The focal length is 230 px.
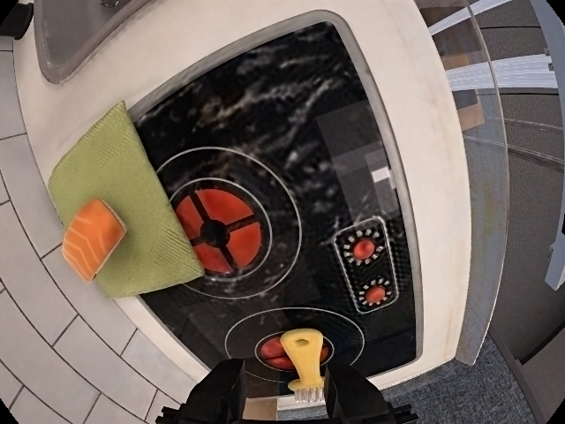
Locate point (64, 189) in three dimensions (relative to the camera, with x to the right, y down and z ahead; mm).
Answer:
(-148, -15, 108)

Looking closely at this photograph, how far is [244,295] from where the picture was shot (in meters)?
0.13

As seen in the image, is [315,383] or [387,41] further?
[315,383]

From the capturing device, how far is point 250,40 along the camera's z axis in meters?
0.08

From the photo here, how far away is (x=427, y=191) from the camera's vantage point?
0.11m

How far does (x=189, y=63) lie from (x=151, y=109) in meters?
0.03

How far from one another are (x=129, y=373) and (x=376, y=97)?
25.5 centimetres

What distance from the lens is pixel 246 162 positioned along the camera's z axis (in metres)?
0.10

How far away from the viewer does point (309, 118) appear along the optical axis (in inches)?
3.80

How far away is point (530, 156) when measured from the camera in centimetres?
28.3

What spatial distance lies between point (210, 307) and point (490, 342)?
1.504 ft

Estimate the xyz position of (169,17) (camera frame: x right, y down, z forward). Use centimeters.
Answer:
(-5.8, -10.0, 8.0)

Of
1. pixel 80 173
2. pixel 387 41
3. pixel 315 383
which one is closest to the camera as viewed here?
pixel 387 41

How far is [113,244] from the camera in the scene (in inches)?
3.93

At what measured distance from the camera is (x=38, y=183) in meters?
0.11

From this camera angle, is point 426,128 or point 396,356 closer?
point 426,128

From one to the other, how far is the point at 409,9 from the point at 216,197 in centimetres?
14.2

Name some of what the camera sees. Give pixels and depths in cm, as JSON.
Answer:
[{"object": "yellow brush", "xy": [312, 388], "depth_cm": 14.8}, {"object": "green cloth", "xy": [158, 230], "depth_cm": 11.6}]
